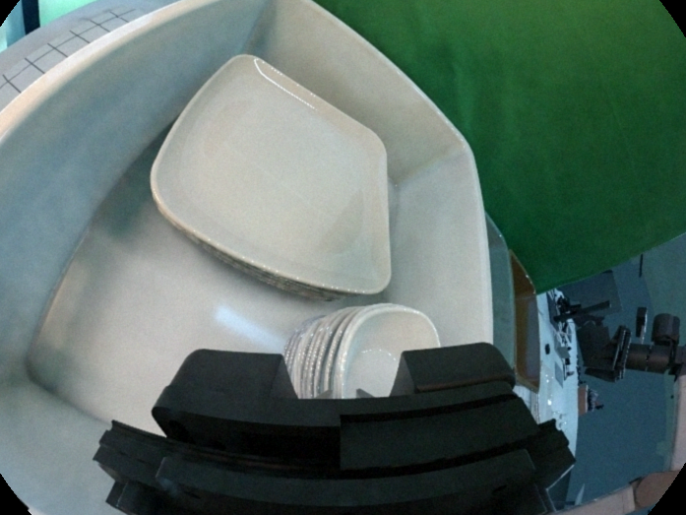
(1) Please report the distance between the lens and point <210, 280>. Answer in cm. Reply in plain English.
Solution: I'd say 23.3 cm.
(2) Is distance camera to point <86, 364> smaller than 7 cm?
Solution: no
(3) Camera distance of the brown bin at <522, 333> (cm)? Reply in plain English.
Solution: 61.1 cm from the camera.
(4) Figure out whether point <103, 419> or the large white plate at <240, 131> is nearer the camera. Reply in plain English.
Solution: Point <103, 419> is nearer.
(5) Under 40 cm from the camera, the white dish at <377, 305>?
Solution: yes
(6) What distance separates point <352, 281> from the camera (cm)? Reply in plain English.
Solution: 25.0 cm or so.
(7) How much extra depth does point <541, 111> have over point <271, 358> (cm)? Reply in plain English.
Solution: Around 29.3 cm, I think.
